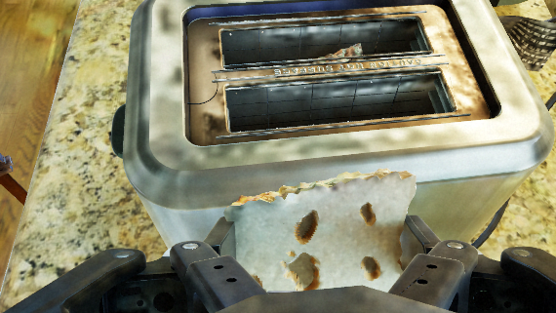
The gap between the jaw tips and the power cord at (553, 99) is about 33.7 centimeters.
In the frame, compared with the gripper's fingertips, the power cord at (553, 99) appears higher.
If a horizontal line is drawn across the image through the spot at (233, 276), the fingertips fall above it.
